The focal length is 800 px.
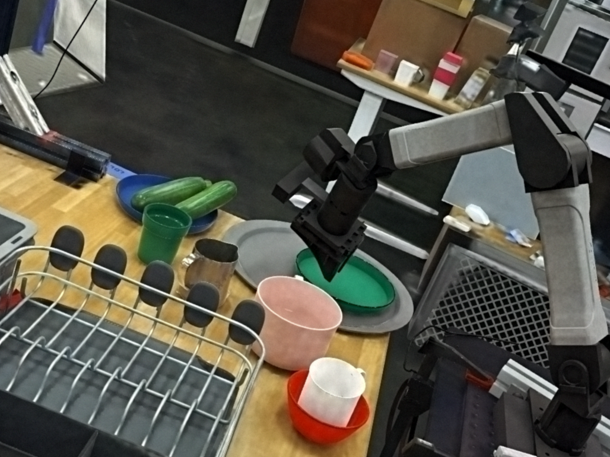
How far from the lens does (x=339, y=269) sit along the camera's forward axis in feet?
4.33

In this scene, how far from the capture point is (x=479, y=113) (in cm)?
102.7

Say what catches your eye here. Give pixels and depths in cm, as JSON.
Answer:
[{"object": "dark grey holder", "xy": [3, 420], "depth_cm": 68.5}, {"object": "green cup", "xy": [162, 247], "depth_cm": 121.6}]

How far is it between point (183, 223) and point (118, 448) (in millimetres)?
615

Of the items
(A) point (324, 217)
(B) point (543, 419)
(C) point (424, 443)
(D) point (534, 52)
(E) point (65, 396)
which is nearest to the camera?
(E) point (65, 396)

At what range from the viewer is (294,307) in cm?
119.8

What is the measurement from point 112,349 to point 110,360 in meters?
0.03

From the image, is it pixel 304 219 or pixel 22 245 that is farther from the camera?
pixel 304 219

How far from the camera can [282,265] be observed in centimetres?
139.0

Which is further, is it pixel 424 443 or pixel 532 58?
pixel 532 58

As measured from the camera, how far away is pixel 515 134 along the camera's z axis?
981mm

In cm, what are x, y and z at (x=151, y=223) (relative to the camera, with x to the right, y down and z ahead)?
(-23.1, -0.7, 119.8)

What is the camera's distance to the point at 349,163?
1141 mm

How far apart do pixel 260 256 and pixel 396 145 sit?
15.39 inches

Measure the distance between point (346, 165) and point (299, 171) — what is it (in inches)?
4.71

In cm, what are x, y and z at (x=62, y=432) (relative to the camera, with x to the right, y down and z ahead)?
(-20.7, 17.5, 68.1)

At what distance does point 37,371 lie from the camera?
0.90 m

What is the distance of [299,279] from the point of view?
1179 mm
